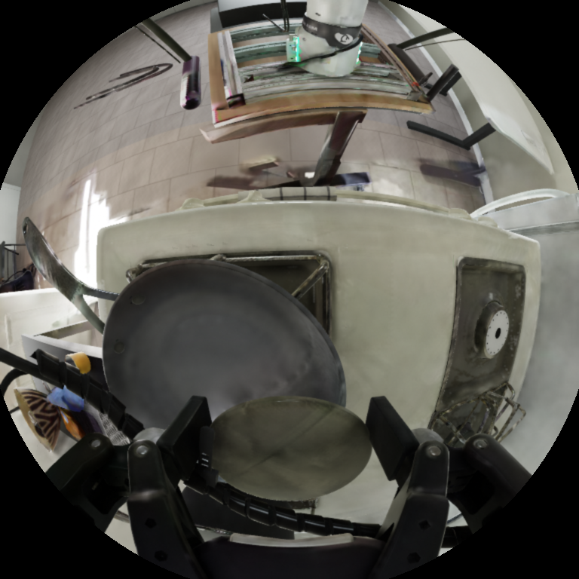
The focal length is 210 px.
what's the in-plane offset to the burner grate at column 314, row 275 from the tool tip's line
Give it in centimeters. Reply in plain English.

To face the burner grate at column 314, row 275 head-on, the hand should translate 2.1 cm right and 6.5 cm up.

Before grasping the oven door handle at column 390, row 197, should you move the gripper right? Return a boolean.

true

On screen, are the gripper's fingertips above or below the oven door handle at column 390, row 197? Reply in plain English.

The gripper's fingertips appear below the oven door handle at column 390, row 197 in the camera image.

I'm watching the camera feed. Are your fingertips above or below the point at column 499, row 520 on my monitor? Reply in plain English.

The fingertips appear above the point at column 499, row 520 in the camera image.

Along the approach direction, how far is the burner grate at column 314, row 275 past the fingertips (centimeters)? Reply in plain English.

Ignoring sideways offset, the burner grate at column 314, row 275 is ahead of the fingertips along the approach axis by 7.8 cm.

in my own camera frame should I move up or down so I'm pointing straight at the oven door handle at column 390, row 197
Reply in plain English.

The gripper, to aim squarely at the oven door handle at column 390, row 197, must move in the image up.

